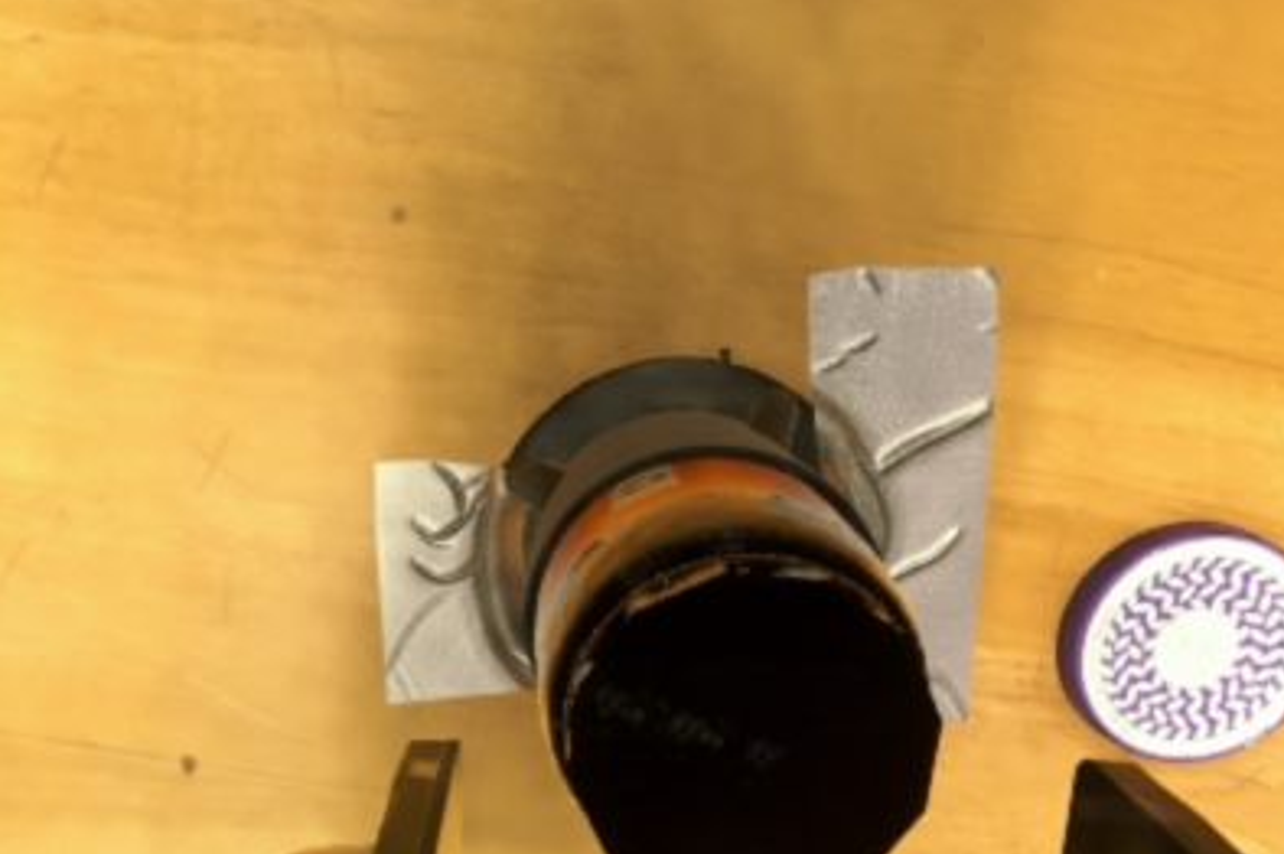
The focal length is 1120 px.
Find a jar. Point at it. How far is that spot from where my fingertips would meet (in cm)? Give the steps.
Where the fingertips would meet: pixel (741, 769), depth ≈ 16.9 cm
Jar: pixel (718, 591), depth ≈ 18.1 cm
Ahead = object depth - fingertip depth = 18.1 - 16.9 = 1.2 cm
Right of the fingertips ≈ -0.1 cm
Down from the fingertips ≈ -2.7 cm
Straight-line distance = √(ahead² + right² + down²) = √(1.2² + (-0.1)² + (-2.7)²) = 3.0 cm
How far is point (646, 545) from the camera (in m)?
0.19
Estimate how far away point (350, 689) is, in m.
0.33
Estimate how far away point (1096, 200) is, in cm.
28.1
